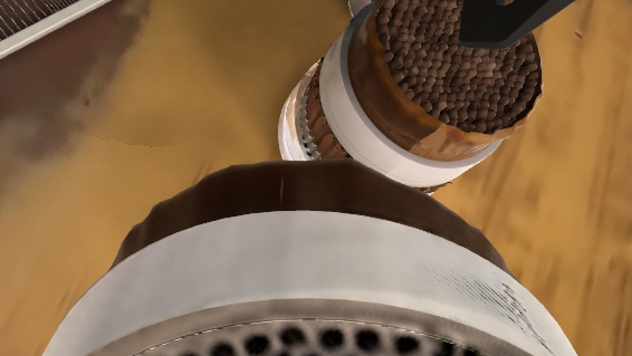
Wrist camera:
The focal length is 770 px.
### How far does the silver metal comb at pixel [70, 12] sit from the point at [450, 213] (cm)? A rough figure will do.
28cm.

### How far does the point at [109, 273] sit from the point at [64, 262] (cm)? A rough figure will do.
24cm.

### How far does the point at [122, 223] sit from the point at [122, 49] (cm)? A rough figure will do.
9cm.

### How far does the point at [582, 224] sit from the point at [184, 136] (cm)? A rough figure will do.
23cm.

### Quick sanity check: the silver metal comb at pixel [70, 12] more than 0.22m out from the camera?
Yes.

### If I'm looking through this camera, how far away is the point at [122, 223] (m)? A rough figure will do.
0.34m.

